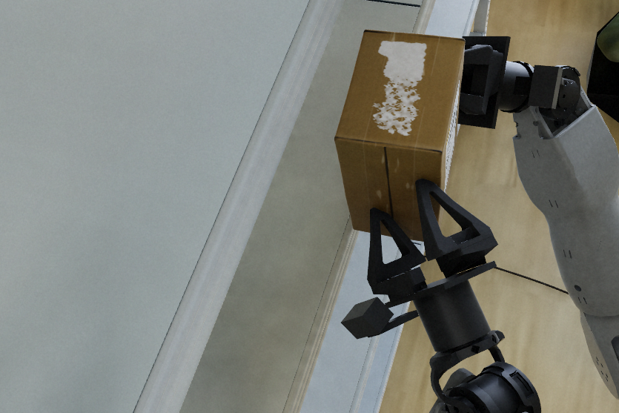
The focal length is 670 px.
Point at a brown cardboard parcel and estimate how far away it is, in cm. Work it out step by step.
Pixel: (394, 91)
Edge pixels: (387, 212), (407, 32)
Apparent size = √((407 - 387)² + (212 - 32)²) = 181 px
Actual size ≈ 18.3 cm
Depth = focal length × actual size / apparent size = 670 × 18.3 / 181 = 67.7 cm
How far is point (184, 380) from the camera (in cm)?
43.1
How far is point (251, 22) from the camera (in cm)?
51.5
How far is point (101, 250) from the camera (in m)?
0.445
